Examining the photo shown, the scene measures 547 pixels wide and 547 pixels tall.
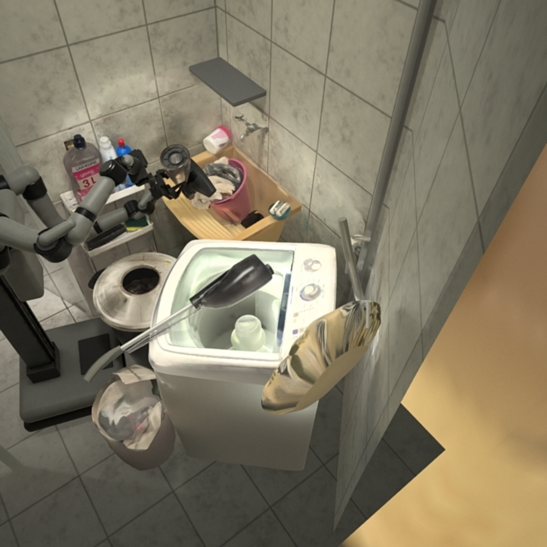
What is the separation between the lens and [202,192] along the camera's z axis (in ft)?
6.576

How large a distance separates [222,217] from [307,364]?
48.09 inches

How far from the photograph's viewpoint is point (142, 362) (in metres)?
2.427

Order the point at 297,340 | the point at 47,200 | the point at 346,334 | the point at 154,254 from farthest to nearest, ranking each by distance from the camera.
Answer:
the point at 154,254, the point at 47,200, the point at 297,340, the point at 346,334

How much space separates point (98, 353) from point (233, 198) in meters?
1.012

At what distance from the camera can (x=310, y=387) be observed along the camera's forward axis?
130.1cm

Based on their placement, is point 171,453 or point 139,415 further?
point 171,453

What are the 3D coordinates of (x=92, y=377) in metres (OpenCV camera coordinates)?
(-0.576, 0.331, 1.520)

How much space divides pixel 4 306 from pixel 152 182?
748 millimetres

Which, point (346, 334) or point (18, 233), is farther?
point (18, 233)

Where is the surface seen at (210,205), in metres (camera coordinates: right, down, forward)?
(-0.286, -0.308, 2.157)

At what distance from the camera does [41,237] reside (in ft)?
4.398

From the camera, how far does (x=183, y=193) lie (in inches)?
79.57

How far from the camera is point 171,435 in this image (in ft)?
6.895

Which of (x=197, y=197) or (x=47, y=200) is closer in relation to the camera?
(x=47, y=200)

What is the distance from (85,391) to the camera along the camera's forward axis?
2225mm

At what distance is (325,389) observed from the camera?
4.485 ft

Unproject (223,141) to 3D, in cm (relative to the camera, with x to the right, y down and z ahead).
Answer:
(-24.2, -64.1, 231.4)

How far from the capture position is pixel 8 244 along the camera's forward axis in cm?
140.0

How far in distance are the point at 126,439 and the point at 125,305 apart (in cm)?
57.4

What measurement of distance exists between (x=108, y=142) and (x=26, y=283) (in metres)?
0.649

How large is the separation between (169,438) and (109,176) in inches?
46.76

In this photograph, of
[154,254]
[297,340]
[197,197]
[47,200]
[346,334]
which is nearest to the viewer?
[346,334]
